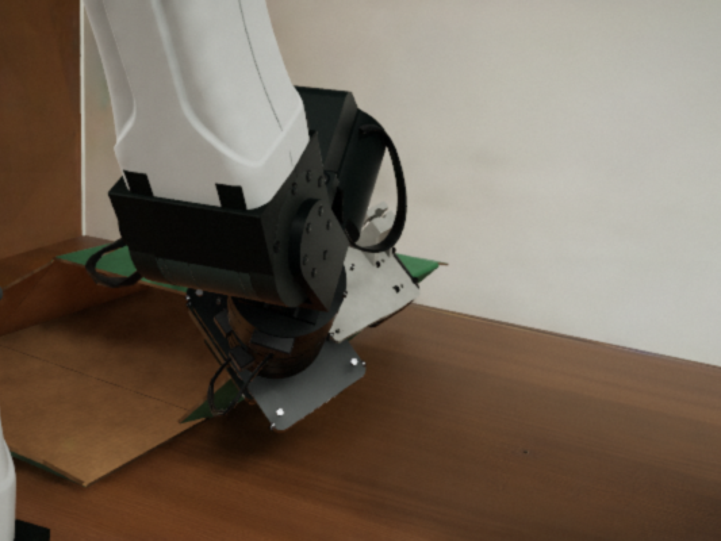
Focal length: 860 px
Where along the depth axis is point column 102, row 495, counting from the camera in millimeters? -> About 537 mm.
Point column 360, row 91 is less than 600 mm from camera, true? True or false? -> False.
Let me know the depth of point column 598, row 480. I need it in millimeters. -> Approximately 603 mm.
Is it more than 200 mm from the camera to point column 130, row 81? True or false? -> True.
Q: distance between point column 598, row 480 and point column 102, row 495 in millimeters? -> Approximately 334 mm.
At what distance from the camera does point column 187, row 76 appear in millimeters? -> The camera is 289 mm from point column 187, row 76.
